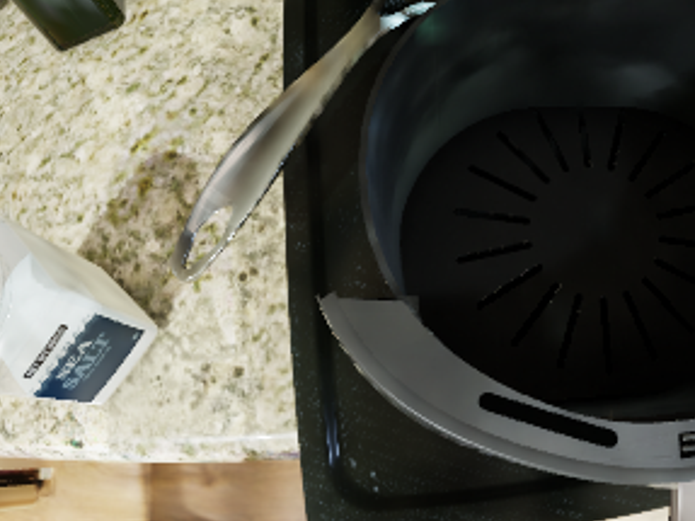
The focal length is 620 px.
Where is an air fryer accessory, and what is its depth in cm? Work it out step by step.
Pixel: (611, 236)
Endpoints: (583, 150), (583, 397)
Apparent size = 397 - 150 = 247 px
Actual size ≈ 13.0 cm
Distance from the camera = focal length * actual size / apparent size = 620 * 13.0 / 247 = 32.6 cm
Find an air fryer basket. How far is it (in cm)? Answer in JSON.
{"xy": [676, 59], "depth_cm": 28.3}
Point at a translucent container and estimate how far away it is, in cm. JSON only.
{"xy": [73, 306], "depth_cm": 27.9}
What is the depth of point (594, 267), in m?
0.307
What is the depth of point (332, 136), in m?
0.368
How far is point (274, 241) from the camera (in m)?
0.401
